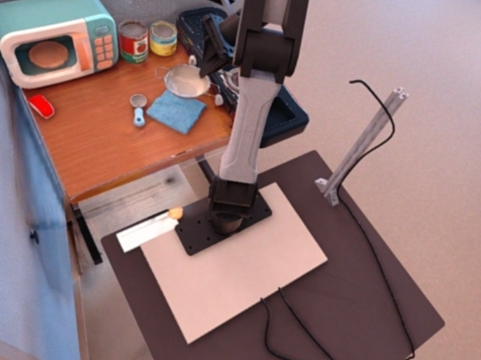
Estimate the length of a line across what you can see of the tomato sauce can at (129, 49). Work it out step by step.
Real span ≈ 6.3 cm
Endpoints: (120, 49), (147, 49)
Span in the image = 147 - 120 = 27 px
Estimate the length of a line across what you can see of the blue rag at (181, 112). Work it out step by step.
Real span ≈ 11.0 cm
Endpoints: (155, 99), (196, 120)
Span in the image = √((196 - 155)² + (120 - 99)²) = 46 px
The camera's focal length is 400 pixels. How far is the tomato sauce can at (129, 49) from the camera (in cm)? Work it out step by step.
Distance from the camera = focal length × real span / span in the image = 400 × 6.3 / 27 = 93.3 cm
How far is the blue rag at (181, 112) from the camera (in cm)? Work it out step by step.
Distance from the camera = focal length × real span / span in the image = 400 × 11.0 / 46 = 95.7 cm
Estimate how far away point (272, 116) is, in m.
0.989
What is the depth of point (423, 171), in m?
1.980
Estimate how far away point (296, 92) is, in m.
2.080
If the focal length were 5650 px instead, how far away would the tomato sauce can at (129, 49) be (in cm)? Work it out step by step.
Distance from the camera = focal length × real span / span in the image = 5650 × 6.3 / 27 = 1318.3 cm
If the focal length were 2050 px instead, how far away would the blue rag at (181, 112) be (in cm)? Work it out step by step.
Distance from the camera = focal length × real span / span in the image = 2050 × 11.0 / 46 = 490.2 cm
